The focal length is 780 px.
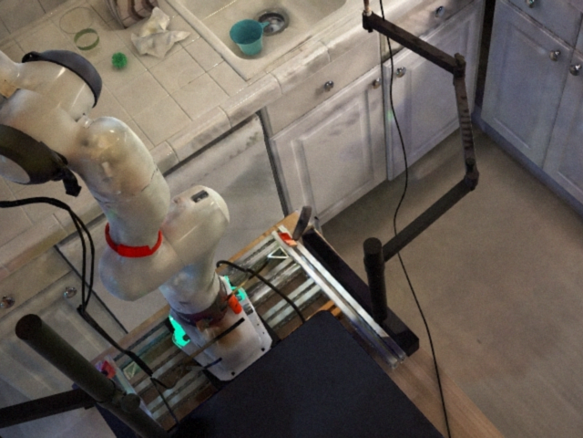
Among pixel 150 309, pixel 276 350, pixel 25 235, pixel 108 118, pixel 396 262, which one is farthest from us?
pixel 396 262

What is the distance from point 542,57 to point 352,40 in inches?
24.88

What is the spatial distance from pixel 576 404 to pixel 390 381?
1.21 m

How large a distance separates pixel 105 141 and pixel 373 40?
1128 mm

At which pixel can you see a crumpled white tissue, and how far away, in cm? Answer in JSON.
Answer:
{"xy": [167, 41], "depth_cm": 204.3}

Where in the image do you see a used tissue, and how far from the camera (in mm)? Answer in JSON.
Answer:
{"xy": [158, 17], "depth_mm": 2070}

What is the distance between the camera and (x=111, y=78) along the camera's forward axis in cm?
201.4

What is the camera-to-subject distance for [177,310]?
1.52m

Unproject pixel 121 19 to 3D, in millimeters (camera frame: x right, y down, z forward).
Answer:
(-450, -527, 2065)

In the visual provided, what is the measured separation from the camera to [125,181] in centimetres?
117.0

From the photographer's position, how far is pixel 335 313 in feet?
5.41

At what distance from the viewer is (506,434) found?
91.36 inches

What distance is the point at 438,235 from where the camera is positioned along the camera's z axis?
268.5cm

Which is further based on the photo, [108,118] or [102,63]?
[102,63]

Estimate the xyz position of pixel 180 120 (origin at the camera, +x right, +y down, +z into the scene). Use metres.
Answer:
(-0.272, -0.240, 1.912)

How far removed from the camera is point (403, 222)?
273.1cm

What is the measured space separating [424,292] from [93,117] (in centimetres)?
123.6

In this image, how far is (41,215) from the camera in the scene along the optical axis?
182.4 centimetres

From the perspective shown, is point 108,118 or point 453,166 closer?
point 108,118
